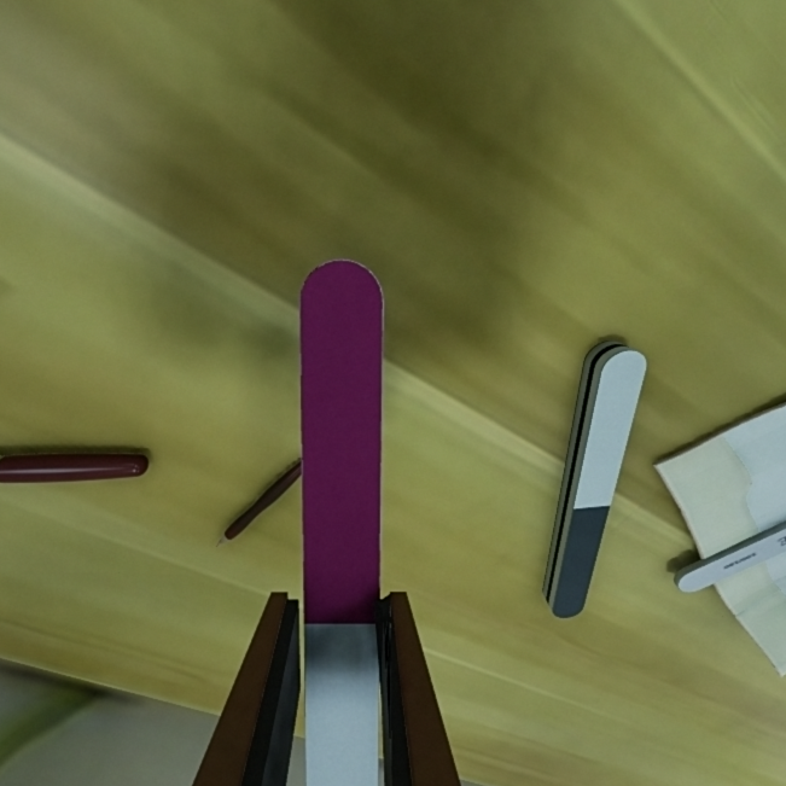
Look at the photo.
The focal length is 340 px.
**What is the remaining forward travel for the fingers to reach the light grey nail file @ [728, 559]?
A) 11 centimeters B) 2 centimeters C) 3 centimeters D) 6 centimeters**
A

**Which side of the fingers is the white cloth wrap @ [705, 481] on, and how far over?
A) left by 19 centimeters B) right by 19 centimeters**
B

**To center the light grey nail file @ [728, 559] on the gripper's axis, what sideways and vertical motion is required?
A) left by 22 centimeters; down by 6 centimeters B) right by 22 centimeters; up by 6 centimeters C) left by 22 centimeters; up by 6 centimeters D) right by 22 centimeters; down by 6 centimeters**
D

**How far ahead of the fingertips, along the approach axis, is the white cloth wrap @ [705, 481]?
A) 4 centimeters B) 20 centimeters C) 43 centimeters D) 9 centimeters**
D

